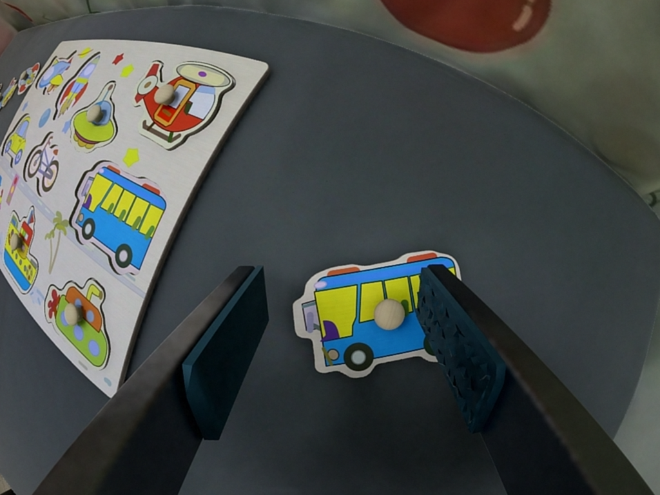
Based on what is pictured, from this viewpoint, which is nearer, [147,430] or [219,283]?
[147,430]

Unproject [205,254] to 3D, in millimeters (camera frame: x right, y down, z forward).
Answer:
(-63, 4, 140)

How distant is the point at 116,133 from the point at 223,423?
18.5 cm

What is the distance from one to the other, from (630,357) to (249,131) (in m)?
0.299

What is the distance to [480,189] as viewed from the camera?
14.0 centimetres

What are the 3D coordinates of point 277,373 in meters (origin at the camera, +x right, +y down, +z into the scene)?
(-0.025, 0.061, 0.132)

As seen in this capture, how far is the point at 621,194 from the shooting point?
0.446ft

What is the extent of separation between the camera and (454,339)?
0.060 meters

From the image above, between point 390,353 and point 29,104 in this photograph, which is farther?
point 29,104

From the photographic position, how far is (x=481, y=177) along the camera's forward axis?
14.0cm

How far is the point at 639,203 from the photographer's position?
0.135m

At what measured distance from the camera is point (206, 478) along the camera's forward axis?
0.124 m

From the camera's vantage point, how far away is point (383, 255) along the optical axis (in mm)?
137

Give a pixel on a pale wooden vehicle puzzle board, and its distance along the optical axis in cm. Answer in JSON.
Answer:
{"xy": [99, 195], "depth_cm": 14.2}

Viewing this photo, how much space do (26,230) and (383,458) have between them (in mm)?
290

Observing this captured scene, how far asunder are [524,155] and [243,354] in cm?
17.6

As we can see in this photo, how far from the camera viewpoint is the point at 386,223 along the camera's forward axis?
0.457 ft

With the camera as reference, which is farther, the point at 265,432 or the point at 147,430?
the point at 265,432
